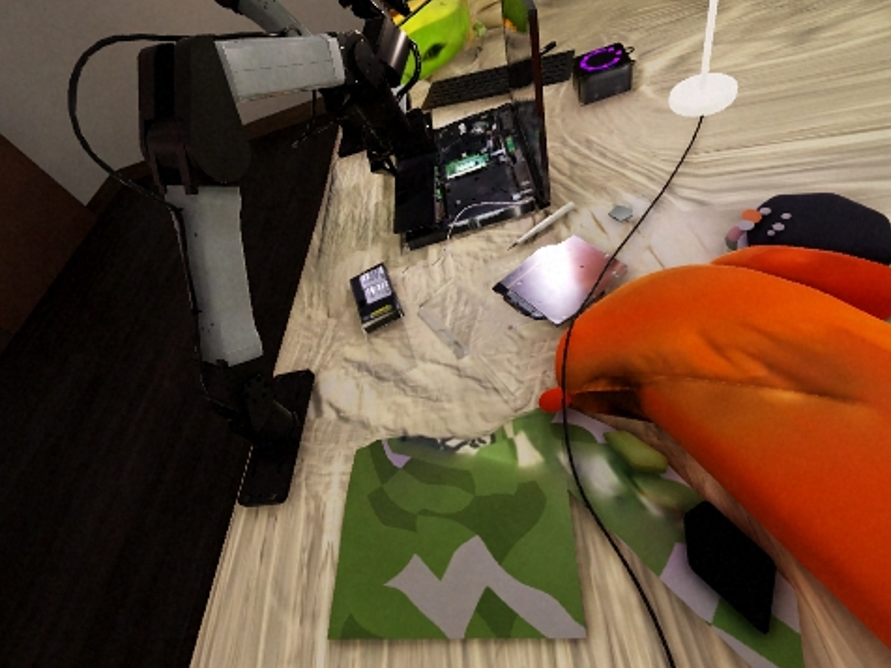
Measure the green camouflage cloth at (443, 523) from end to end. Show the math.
True span ≈ 26.0 cm
Opposite edges: (342, 525), (572, 522)
Span in the image = sqrt((572 - 342)^2 + (525 - 522)^2) = 230 px
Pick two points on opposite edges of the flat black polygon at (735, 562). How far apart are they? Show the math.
True span ≈ 5.3 cm
Opposite edges: (712, 589), (754, 542)
Span in the image = sqrt((754 - 712)^2 + (589 - 542)^2) = 63 px
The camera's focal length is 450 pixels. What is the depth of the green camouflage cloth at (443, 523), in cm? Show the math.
Depth = focal length * true span / span in the image = 450 * 26.0 / 230 = 50.9 cm
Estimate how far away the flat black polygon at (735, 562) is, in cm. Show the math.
Depth = focal length * true span / span in the image = 450 * 5.3 / 63 = 37.9 cm
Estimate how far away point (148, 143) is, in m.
0.455
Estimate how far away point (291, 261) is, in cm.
174.5
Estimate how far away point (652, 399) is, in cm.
42.9
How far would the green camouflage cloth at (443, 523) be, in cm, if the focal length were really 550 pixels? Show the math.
Depth = focal length * true span / span in the image = 550 * 26.0 / 230 = 62.2 cm
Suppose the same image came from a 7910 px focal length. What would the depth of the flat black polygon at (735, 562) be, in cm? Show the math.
Depth = focal length * true span / span in the image = 7910 * 5.3 / 63 = 665.4 cm
